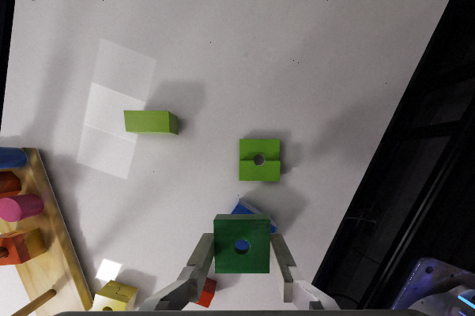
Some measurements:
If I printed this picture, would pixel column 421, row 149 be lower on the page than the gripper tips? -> no
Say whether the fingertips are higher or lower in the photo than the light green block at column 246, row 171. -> lower
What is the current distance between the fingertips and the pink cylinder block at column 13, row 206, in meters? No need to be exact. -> 0.31 m
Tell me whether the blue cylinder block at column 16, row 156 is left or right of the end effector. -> left
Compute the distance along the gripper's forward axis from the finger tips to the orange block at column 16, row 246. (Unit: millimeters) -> 27 mm
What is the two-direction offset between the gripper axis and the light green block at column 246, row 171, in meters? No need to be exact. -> 0.01 m to the right, 0.08 m up
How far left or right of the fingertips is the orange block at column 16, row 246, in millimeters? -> 310 mm to the left
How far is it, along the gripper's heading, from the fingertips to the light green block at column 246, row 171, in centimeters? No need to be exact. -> 5 cm
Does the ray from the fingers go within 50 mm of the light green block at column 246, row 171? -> no
